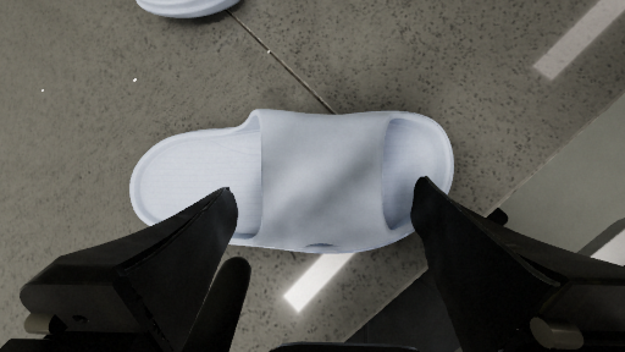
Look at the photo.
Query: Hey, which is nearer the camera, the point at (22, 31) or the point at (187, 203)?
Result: Looking at the point at (22, 31) and the point at (187, 203), the camera sits closer to the point at (187, 203).
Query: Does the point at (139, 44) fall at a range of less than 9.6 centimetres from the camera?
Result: No.
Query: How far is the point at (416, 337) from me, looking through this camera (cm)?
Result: The point at (416, 337) lies at roughly 50.7 centimetres from the camera.
